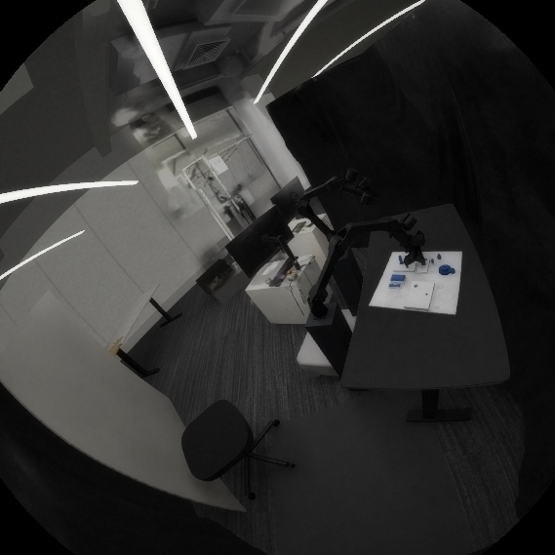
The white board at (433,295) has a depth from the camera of 0.79 m.
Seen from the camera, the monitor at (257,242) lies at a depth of 2.01 m.
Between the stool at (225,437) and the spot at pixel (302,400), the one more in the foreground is the stool at (225,437).
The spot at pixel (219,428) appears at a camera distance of 1.13 m.
